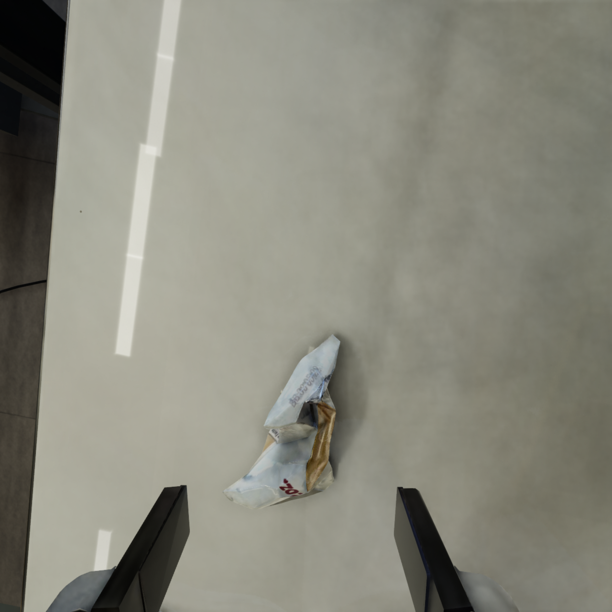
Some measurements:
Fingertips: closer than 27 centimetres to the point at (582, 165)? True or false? true
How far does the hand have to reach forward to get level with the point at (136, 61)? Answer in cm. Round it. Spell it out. seven centimetres
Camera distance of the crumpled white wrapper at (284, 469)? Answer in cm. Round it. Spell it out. fifteen centimetres
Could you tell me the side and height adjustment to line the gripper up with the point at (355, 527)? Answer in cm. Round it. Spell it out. right four centimetres, then down nine centimetres
